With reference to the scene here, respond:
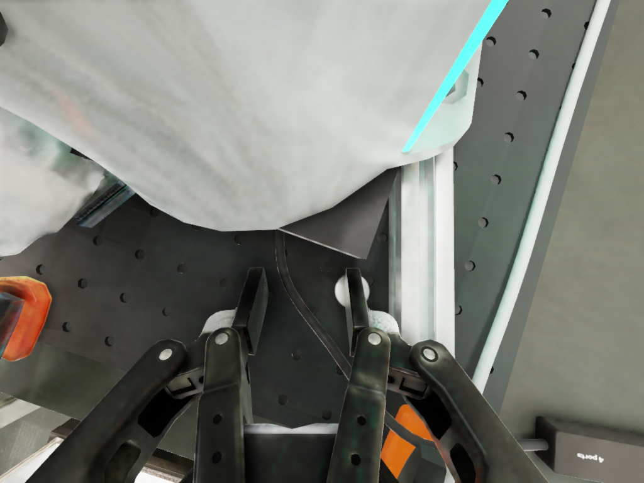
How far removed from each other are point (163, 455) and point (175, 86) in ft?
2.585

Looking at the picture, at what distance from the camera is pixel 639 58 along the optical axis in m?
0.171

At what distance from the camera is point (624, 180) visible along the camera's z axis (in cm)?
16.8

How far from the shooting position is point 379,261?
0.155 metres

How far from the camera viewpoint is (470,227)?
0.155 m

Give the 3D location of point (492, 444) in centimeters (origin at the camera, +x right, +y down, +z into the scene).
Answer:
(4.6, 5.5, 7.5)

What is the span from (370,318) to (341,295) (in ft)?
0.116

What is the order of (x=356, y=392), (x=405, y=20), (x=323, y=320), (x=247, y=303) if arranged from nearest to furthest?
(x=405, y=20) < (x=356, y=392) < (x=247, y=303) < (x=323, y=320)

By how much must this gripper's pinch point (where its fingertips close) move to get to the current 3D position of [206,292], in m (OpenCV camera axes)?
(-0.056, 0.009, 0.007)

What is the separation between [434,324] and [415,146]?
0.262 ft

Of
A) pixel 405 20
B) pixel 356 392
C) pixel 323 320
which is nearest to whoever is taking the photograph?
pixel 405 20

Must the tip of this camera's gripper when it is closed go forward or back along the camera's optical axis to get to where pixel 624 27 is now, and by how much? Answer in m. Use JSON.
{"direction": "forward", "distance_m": 0.024}

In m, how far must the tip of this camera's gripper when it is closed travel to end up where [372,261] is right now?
0.039

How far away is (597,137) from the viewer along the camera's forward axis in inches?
6.65

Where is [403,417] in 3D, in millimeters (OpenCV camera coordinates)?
(42, 91, 143)

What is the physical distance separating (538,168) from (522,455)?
145 millimetres

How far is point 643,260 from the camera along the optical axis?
16.5 centimetres

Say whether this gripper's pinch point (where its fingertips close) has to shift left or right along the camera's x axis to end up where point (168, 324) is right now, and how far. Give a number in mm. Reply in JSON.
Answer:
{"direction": "left", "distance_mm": 76}

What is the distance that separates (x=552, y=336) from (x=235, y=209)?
0.192 meters

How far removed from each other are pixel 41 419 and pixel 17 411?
1338 millimetres

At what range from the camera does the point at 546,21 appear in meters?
0.159

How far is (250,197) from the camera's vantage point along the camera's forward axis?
0.275ft

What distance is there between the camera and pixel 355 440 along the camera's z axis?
7.3 cm

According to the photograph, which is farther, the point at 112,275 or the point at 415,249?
the point at 112,275

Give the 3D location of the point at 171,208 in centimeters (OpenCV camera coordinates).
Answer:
(-5.5, -1.2, 10.1)

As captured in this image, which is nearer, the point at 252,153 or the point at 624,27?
the point at 252,153
